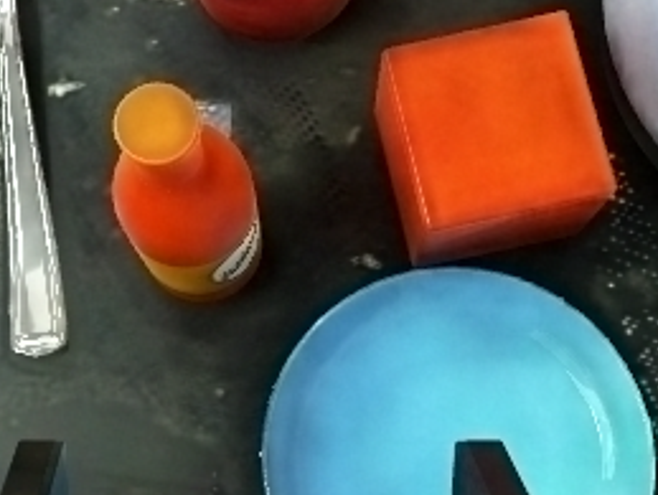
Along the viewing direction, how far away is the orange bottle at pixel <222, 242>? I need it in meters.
0.274 meters
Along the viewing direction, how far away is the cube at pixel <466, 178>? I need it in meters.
0.294 meters
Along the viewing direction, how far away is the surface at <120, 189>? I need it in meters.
0.264 meters
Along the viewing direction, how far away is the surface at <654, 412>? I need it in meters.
0.329 meters
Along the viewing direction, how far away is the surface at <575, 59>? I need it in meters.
0.301 meters
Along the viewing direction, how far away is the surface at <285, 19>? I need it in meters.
0.327 meters
